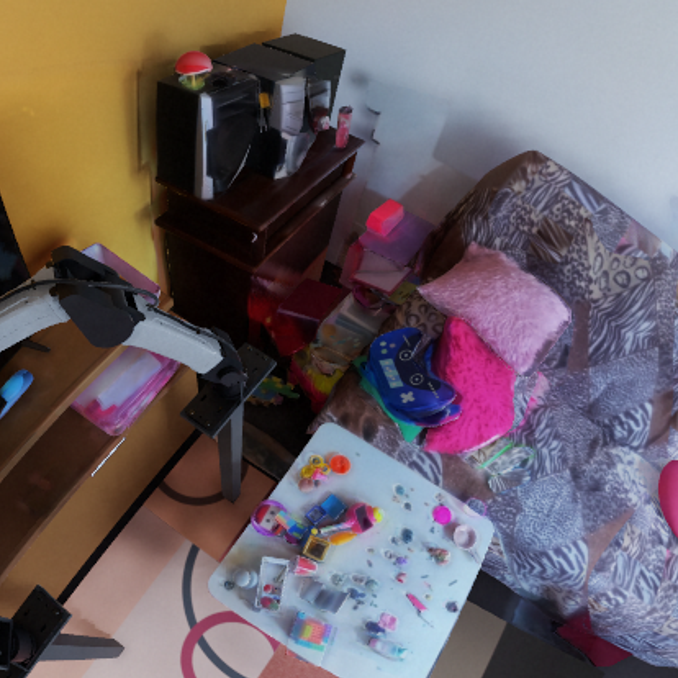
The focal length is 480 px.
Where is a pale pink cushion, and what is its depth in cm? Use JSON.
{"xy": [474, 293], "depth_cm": 117.7}
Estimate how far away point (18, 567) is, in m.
0.876
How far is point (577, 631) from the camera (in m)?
1.429
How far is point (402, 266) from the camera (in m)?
1.548
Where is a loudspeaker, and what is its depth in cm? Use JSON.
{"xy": [207, 146], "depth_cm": 97.9}
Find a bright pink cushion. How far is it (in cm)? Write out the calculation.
Position in the image: (461, 349)
Edge pixels: (464, 451), (476, 332)
Size in pixels = √((476 − 464)² + (451 − 332)²) = 120 px
Physical size ≈ 31.1 cm
Depth = focal length × physical size ÷ size in pixels = 480 × 31.1 ÷ 120 = 124.4 cm
